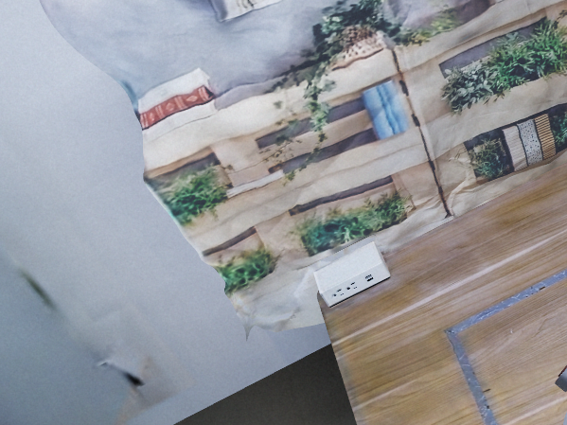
estimated depth of the white box @ (334, 284) (m):
2.20
viewer distance to point (492, 327) (m):
2.01
camera depth of point (478, 347) (m):
1.99
Euclidean distance the white box @ (334, 284) to point (423, 415) (m):
0.36
point (423, 415) z distance from camera (m):
1.94
est. distance point (478, 347) to point (203, 173) (m):
0.59
